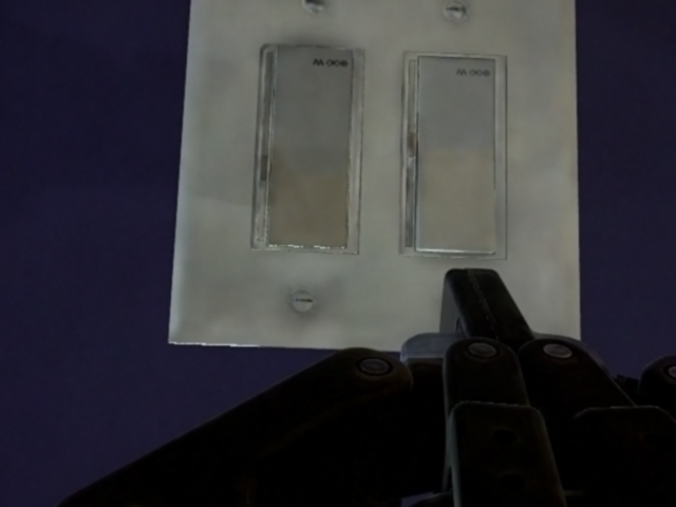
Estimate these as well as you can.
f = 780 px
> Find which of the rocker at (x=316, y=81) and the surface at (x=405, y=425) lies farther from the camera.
the rocker at (x=316, y=81)
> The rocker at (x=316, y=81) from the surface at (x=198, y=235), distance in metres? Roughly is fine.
0.06 metres
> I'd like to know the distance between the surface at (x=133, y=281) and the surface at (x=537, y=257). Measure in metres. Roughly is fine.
0.13 metres
